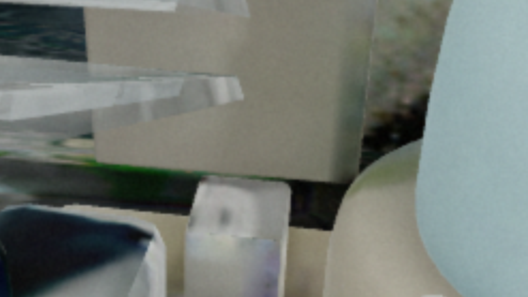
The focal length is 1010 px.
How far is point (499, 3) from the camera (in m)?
0.138
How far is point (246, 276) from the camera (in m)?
0.264
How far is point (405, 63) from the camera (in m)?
0.373
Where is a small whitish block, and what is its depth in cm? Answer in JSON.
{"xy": [244, 285], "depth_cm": 26.6}
